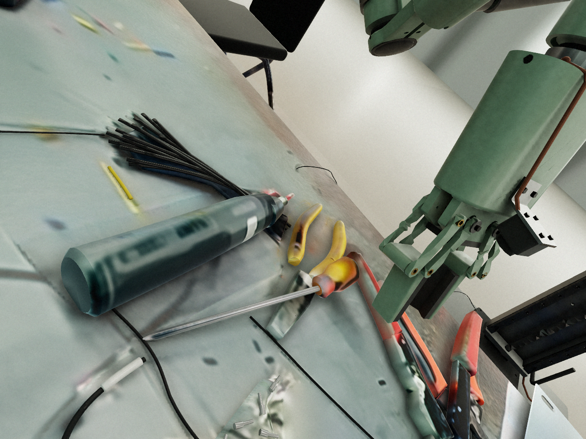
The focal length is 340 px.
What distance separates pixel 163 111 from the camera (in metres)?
0.35

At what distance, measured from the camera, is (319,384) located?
0.24 m

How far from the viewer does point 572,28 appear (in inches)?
8.14

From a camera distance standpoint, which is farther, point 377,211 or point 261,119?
point 377,211

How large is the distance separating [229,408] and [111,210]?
6.05 inches

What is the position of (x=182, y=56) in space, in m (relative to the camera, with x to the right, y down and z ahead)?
(-0.143, -0.212, 0.445)

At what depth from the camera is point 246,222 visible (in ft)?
0.87

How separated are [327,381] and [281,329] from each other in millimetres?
51

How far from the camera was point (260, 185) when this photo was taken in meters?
0.36

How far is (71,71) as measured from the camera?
0.31 metres

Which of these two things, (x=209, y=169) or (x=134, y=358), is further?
(x=209, y=169)

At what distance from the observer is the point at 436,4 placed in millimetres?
336

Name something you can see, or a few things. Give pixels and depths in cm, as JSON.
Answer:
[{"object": "electric screwdriver", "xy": [90, 266], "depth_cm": 17.1}, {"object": "white cylindrical sleeve", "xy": [125, 372], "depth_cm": 17.8}, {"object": "thin black strip", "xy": [171, 401], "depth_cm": 18.4}]

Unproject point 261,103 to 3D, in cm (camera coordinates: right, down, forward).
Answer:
(-4.4, -16.4, 48.4)

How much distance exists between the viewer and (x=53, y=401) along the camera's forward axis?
6.29 inches

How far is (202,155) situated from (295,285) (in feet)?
0.52

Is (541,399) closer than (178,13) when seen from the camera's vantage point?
Yes
